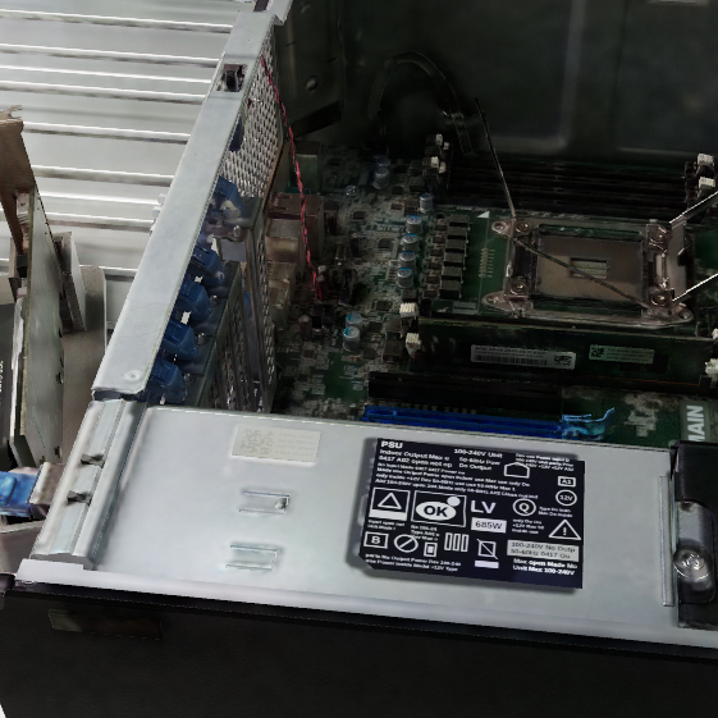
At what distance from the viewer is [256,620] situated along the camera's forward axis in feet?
1.20

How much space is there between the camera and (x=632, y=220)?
702 mm

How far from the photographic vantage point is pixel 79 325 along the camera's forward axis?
0.67 meters

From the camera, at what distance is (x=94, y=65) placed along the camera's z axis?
2.799 ft

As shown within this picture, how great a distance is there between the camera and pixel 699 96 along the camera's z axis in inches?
27.47

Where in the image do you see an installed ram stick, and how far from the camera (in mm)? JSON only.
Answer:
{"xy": [530, 347], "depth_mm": 611}

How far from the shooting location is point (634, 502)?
0.39 meters

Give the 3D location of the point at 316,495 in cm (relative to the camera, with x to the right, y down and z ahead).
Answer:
(-1.2, 4.0, 39.8)

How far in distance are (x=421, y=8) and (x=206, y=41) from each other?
0.749 feet

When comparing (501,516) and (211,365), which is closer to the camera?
(501,516)

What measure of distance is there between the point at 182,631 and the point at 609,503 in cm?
12.7

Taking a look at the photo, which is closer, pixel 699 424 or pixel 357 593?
pixel 357 593

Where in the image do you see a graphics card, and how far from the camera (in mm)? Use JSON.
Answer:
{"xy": [35, 332], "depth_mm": 580}

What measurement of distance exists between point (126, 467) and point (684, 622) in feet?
0.55

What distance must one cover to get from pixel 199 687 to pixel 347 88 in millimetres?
410

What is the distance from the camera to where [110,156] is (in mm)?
788

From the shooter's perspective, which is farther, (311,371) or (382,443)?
(311,371)

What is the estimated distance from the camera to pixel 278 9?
602 millimetres

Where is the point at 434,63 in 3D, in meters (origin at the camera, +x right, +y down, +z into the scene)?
(0.040, -0.158, 0.709)
